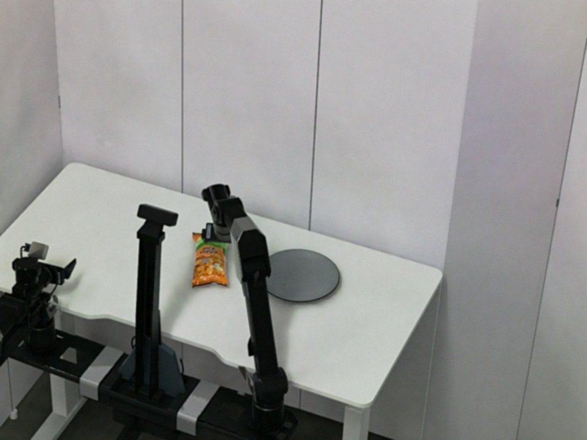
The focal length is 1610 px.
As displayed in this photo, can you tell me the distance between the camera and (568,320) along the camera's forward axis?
4.463 m

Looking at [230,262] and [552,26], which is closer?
[552,26]

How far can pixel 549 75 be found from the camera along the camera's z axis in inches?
162.95

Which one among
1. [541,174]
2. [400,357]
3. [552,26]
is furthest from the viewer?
[400,357]

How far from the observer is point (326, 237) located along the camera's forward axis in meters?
4.595

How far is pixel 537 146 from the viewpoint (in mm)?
4276

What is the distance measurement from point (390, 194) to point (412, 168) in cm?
12.1

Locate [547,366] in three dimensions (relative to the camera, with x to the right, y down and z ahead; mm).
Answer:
(733, 423, 4650)

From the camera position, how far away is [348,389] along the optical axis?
410.9 centimetres

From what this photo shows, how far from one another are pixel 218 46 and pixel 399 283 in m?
0.821

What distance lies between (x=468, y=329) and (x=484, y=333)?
5.0 cm

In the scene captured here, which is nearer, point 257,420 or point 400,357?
point 257,420

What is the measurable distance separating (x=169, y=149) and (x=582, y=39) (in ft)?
4.155

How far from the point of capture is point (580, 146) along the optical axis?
421.4cm

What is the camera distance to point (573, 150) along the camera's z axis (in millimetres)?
4259

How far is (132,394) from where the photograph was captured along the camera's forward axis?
13.974 ft

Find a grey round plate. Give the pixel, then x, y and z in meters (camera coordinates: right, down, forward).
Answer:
[296,270], at (0.009, 0.141, 4.466)

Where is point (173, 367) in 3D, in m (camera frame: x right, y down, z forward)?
(-0.312, 0.383, 4.186)

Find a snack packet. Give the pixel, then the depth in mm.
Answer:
(210, 272), 4395 mm
